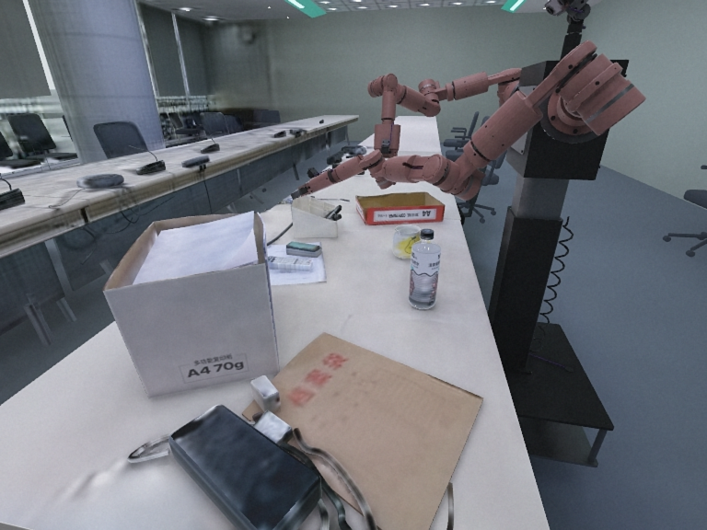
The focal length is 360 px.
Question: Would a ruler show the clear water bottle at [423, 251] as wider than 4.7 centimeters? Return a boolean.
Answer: True

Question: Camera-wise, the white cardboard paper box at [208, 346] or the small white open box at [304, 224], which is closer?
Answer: The white cardboard paper box

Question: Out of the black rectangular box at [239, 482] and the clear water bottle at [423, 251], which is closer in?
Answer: The black rectangular box

